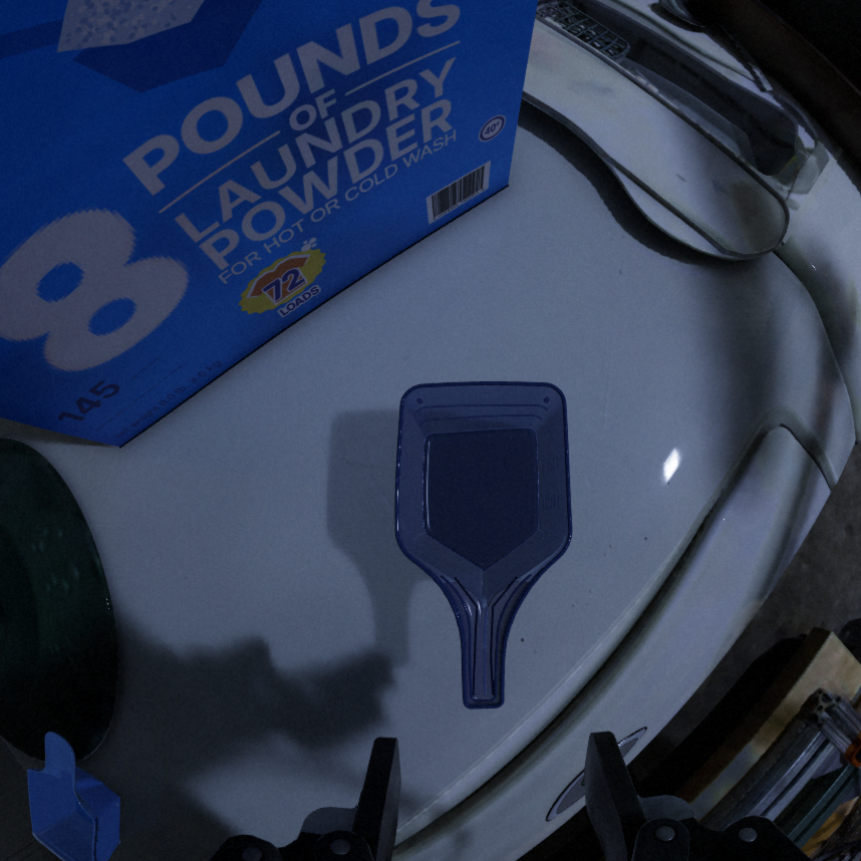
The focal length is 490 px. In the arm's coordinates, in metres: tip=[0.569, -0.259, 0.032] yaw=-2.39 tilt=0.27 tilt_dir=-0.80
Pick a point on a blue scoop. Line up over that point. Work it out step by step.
Blue scoop: at (490, 485)
Going straight down, the gripper lands at: (487, 692)
Offset right in the picture ≈ 0.003 m
Offset up in the picture ≈ 0.086 m
Picture right, in the arm's axes = (cos(yaw), sin(yaw)) = (cos(-2.39), sin(-2.39)) = (-0.731, -0.683)
Picture up, in the arm's axes = (-sin(yaw), cos(yaw)) = (0.683, -0.731)
Move = offset right · picture right + offset up · picture up = 0.003 · (-0.731, -0.683) + 0.086 · (0.683, -0.731) = (0.057, -0.065) m
Goal = tip + move = (0.569, -0.259) + (0.057, -0.065) = (0.626, -0.324) m
Length of the move = √(0.057² + (-0.065)²) = 0.086 m
Lined up before moving (within 0.02 m)? 0.086 ≥ 0.02, so no
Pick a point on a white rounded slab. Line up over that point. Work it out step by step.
White rounded slab: at (638, 127)
Going straight down, the gripper lands at: (487, 692)
Offset right in the picture ≈ 0.103 m
Offset up in the picture ≈ 0.310 m
Picture right, in the arm's axes = (cos(yaw), sin(yaw)) = (cos(-2.39), sin(-2.39)) = (-0.731, -0.683)
Picture up, in the arm's axes = (-sin(yaw), cos(yaw)) = (0.683, -0.731)
Move = offset right · picture right + offset up · picture up = 0.103 · (-0.731, -0.683) + 0.310 · (0.683, -0.731) = (0.136, -0.297) m
Goal = tip + move = (0.569, -0.259) + (0.136, -0.297) = (0.705, -0.556) m
Length of the move = √(0.136² + (-0.297)²) = 0.327 m
Lined up before moving (within 0.02 m)? 0.327 ≥ 0.02, so no
